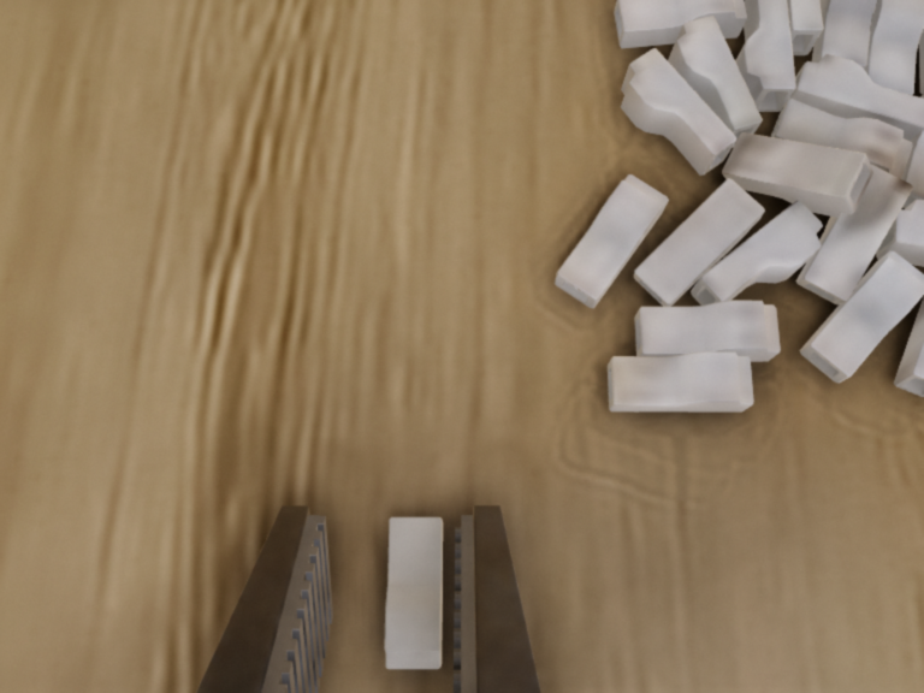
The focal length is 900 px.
wondering how long the white connector seen at (414, 546) is
A rough figure will do.

0.03 meters

Find the true width of the white connector seen at (414, 546). A rough figure will do.

0.01 meters

Find the depth of the loose white connector seen at (663, 271). A rough figure will do.

0.18 meters

Measure the straight-line distance from the loose white connector seen at (663, 271) to the white connector seen at (414, 546). A rough figure will do.

0.07 meters

Distance of the white connector seen at (414, 546) from the lens? A rough figure will do.

0.17 meters

